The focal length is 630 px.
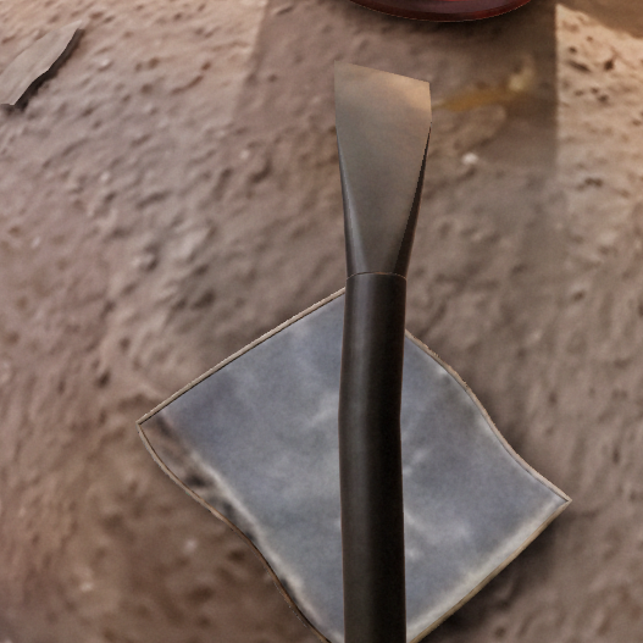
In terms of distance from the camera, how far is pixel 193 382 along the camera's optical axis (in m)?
0.148

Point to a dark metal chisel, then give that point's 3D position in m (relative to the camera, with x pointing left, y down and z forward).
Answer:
(369, 147), at (-0.008, -0.030, 0.105)

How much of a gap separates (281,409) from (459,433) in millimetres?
41

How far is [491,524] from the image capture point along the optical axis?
13.1 cm

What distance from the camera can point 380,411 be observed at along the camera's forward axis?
9.2 cm

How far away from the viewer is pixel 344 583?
90 millimetres

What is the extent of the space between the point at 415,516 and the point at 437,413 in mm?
24

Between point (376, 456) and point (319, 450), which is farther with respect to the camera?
point (319, 450)

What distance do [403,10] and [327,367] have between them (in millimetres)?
110

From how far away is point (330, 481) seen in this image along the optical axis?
0.138 m

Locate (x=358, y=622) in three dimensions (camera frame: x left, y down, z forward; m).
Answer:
(-0.005, 0.045, 0.087)

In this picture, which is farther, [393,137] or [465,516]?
[465,516]

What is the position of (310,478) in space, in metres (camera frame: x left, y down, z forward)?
(0.003, 0.035, 0.139)

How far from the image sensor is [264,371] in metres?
0.147

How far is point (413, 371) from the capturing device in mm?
144

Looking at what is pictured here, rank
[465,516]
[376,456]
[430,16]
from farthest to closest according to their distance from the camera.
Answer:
[430,16], [465,516], [376,456]

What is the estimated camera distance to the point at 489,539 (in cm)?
13.0
